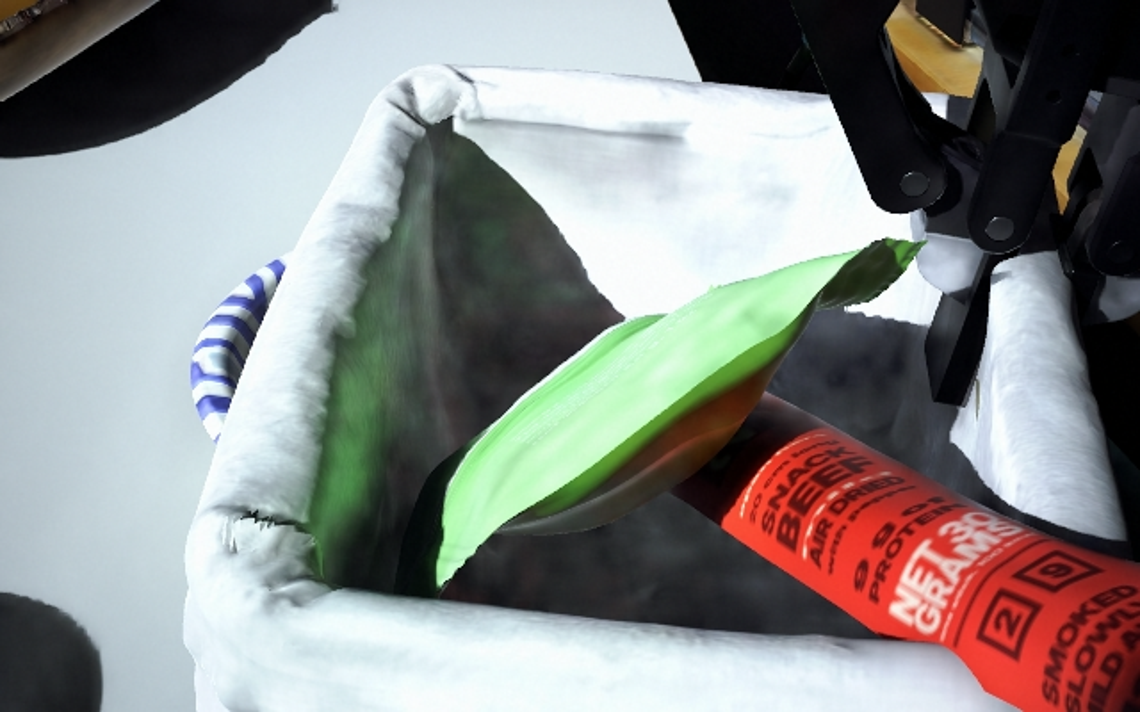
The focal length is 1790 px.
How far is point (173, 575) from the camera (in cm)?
50.4
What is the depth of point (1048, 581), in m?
0.25
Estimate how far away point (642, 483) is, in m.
0.31
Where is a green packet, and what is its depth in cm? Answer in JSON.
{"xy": [608, 420], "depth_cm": 28.3}
